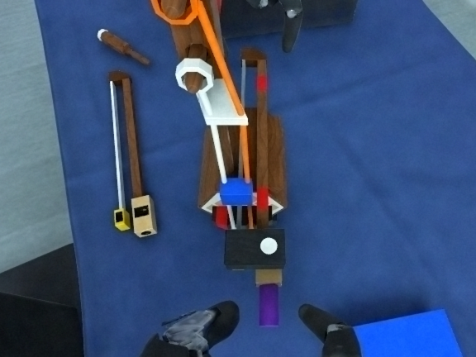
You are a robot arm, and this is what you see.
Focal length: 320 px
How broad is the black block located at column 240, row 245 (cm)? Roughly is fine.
around 3 centimetres
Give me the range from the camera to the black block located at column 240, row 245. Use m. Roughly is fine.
around 0.21 metres
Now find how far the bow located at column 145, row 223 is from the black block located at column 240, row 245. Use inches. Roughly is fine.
around 6 inches
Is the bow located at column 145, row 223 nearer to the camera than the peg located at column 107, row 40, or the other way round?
the bow
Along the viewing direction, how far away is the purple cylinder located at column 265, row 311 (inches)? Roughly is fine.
around 8 inches
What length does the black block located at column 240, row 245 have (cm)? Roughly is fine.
around 4 centimetres
